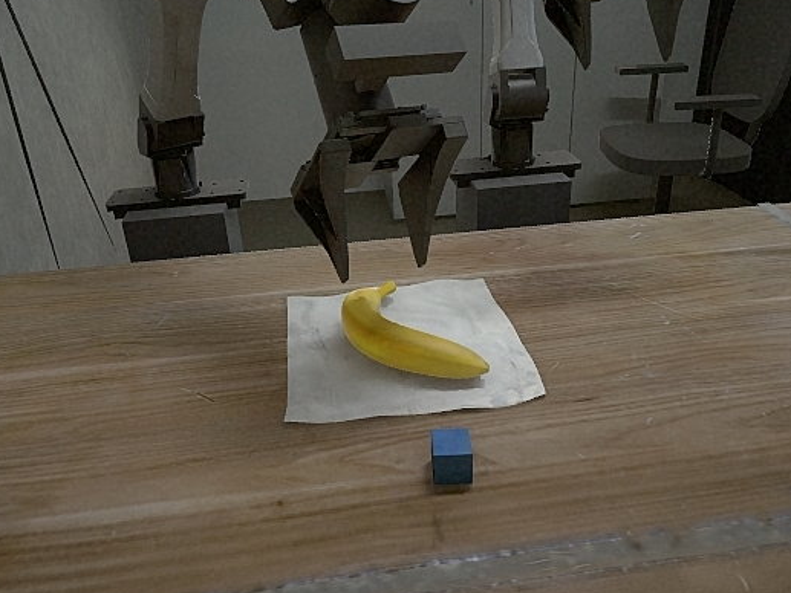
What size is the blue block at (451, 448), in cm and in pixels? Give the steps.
Real size ~ 3.5 cm
Endpoints: (450, 429), (453, 484)
Apparent size = sqrt((453 - 450)**2 + (484 - 429)**2) = 55 px
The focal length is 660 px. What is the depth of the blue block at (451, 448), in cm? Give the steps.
Distance from the camera = focal length * real size / apparent size = 660 * 3.5 / 55 = 42.0 cm
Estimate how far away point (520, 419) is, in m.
0.493
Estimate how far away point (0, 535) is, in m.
0.421
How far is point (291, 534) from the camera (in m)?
0.409
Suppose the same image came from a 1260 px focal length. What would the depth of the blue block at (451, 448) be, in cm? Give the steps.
Distance from the camera = focal length * real size / apparent size = 1260 * 3.5 / 55 = 80.2 cm
